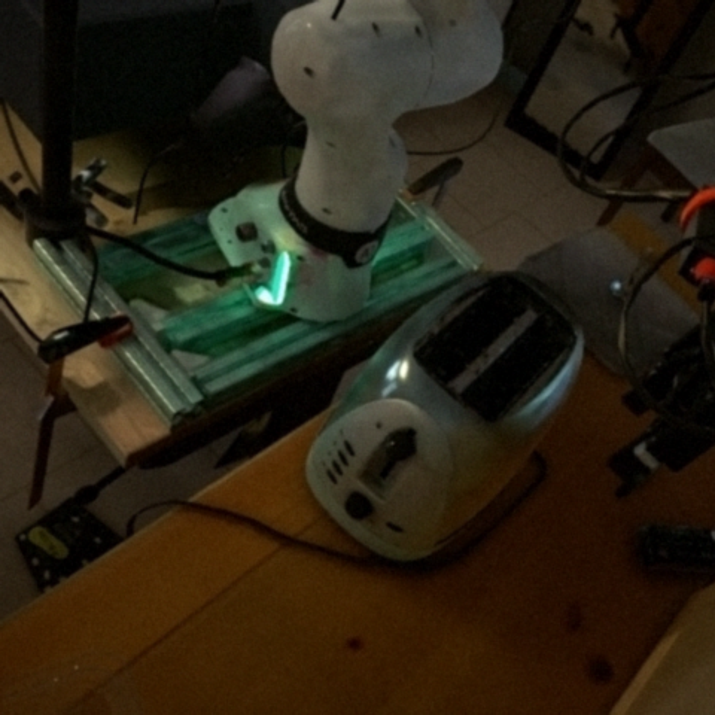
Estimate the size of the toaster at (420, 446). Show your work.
True size ≈ 28.7 cm
Edge pixels: (353, 537), (543, 284)
Size in the image = sqrt((543 - 353)^2 + (537 - 284)^2) = 316 px
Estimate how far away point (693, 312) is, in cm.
115.7
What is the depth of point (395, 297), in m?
1.103
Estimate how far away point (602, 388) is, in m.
1.013
